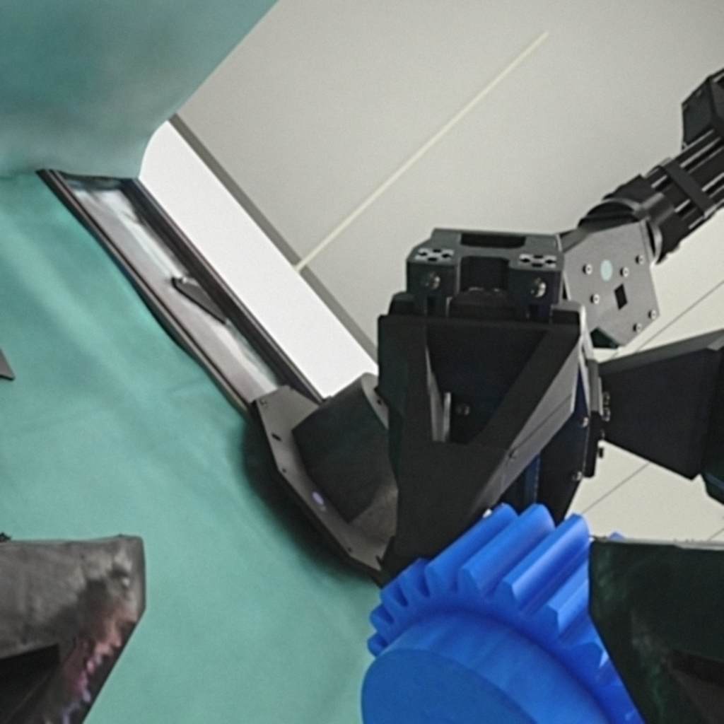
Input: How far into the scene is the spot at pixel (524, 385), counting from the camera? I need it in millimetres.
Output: 208 mm
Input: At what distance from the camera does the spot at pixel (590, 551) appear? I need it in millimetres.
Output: 116 mm
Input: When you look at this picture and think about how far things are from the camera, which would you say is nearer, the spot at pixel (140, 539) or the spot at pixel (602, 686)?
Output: the spot at pixel (140, 539)
